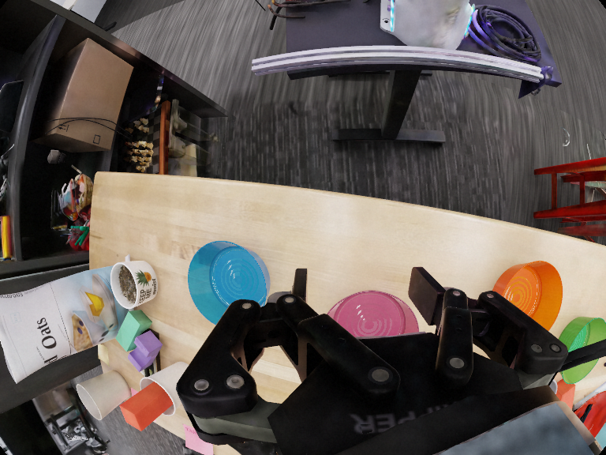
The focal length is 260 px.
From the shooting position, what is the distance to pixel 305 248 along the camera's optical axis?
0.34 meters

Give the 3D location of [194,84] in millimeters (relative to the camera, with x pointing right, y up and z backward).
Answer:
(-783, 1027, -1546)

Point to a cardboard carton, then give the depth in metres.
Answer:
(91, 65), 0.523 metres

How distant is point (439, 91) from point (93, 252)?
5.290 feet

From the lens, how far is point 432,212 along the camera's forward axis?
29.9 centimetres

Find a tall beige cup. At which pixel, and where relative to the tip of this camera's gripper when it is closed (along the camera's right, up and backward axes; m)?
(105,389), offset (-0.486, -0.336, -0.218)

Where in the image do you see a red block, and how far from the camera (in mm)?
(154, 399), 286 mm

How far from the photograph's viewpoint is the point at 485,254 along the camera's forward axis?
28.3cm

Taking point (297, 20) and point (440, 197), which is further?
point (440, 197)

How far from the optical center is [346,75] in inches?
49.22

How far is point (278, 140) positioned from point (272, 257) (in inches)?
44.80

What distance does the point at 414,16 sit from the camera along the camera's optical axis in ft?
0.96

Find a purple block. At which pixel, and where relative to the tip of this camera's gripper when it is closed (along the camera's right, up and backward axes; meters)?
(146,359), offset (-0.330, -0.215, -0.214)

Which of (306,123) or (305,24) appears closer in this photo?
(305,24)

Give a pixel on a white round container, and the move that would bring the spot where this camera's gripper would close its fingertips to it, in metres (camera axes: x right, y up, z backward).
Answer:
(147, 289), offset (-0.297, -0.073, -0.208)

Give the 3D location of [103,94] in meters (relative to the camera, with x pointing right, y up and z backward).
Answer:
(-0.687, 0.458, -0.615)

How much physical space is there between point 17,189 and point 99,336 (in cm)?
52.1

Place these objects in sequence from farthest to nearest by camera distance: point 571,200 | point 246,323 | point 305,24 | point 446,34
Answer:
point 571,200 → point 305,24 → point 446,34 → point 246,323

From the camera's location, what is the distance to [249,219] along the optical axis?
13.97 inches

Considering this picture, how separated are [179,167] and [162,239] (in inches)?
47.01

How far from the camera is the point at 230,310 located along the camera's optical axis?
3.96 inches

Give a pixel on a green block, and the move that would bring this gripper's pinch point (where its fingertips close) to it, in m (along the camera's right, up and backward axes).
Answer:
(129, 329), offset (-0.354, -0.156, -0.210)

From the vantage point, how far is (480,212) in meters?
1.11
